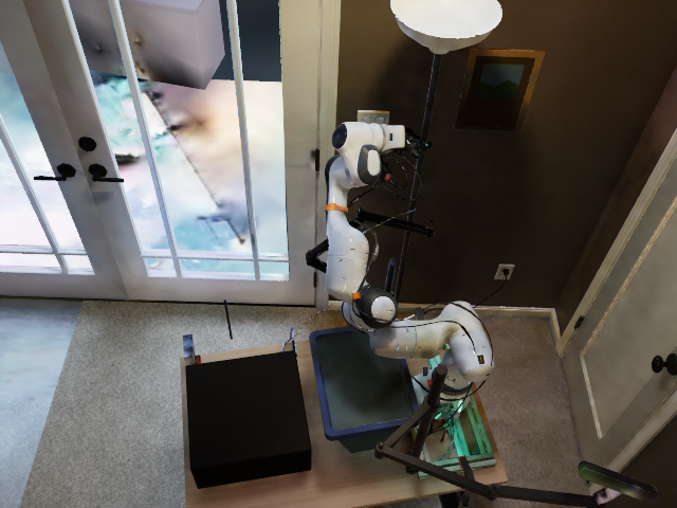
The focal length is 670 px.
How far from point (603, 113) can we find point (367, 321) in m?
1.23

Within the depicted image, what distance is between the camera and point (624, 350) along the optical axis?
2.52 meters

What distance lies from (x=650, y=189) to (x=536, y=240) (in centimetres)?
62.0

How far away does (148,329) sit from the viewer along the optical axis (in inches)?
125.56

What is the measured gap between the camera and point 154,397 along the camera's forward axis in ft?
9.75

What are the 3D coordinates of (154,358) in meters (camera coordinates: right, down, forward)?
(-0.844, 0.479, 3.094)

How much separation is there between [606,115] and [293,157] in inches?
44.40

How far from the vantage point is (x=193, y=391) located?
2061 mm

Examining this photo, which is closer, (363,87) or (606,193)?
(363,87)

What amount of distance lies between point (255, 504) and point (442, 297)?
1.52 m

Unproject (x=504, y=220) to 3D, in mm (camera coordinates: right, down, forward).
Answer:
(686, -138, 2787)

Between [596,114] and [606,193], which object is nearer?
[596,114]

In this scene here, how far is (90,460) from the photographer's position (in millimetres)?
2781

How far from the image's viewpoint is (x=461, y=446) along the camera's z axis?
2.12 m

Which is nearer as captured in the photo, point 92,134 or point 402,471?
point 402,471

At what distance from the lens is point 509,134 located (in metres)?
2.43

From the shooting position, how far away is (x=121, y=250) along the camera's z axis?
297.2 centimetres
